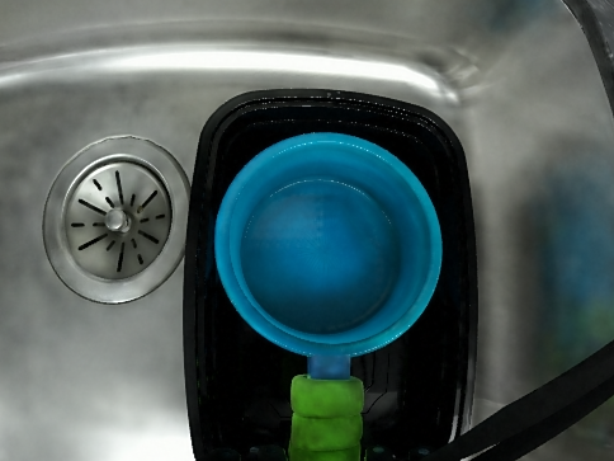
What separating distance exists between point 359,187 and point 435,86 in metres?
0.108

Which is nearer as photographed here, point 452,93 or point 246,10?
point 246,10

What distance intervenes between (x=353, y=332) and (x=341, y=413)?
0.054m

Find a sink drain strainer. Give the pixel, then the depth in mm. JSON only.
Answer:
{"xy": [102, 207], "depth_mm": 242}

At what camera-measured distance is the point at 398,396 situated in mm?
221

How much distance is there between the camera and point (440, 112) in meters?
0.260

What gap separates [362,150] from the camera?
198 mm

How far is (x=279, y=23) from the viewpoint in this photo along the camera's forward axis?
0.221 m

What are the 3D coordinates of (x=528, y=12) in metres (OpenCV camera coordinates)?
(0.131, -0.132, 0.165)

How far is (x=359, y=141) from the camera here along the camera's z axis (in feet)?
0.649

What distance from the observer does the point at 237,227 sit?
7.85 inches

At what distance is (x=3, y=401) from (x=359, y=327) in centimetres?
26.4

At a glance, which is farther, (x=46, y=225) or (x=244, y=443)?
(x=46, y=225)

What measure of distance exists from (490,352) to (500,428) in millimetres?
159

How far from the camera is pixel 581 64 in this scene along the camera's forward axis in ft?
0.481

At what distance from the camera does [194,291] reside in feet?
0.559

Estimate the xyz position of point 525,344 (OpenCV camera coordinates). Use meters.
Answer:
(0.130, 0.067, 0.185)

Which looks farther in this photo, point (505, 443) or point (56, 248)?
point (56, 248)

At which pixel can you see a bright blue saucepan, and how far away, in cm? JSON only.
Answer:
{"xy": [330, 230], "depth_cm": 22.6}
